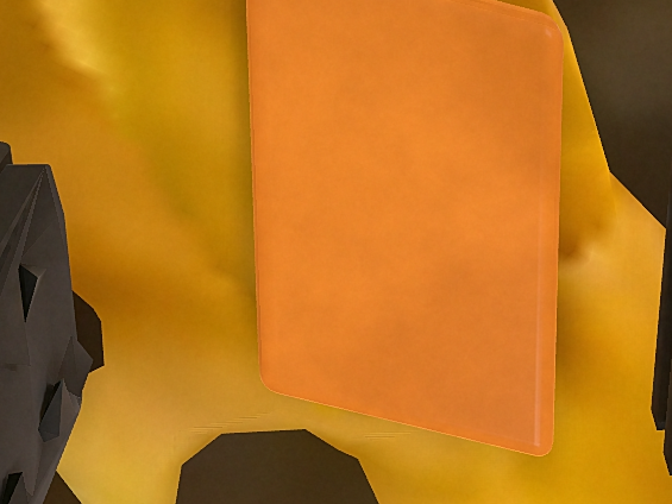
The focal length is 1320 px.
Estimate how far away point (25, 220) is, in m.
0.06
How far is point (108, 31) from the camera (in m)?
0.08
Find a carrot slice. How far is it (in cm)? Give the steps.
Location: (372, 250)
Edges: (253, 195), (559, 203)
Size in pixels = sqrt((559 - 253)^2 + (203 - 195)^2) = 306 px
True size ≈ 1.9 cm
Depth = focal length * true size / size in pixels = 1320 * 1.9 / 306 = 8.2 cm
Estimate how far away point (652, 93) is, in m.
0.11
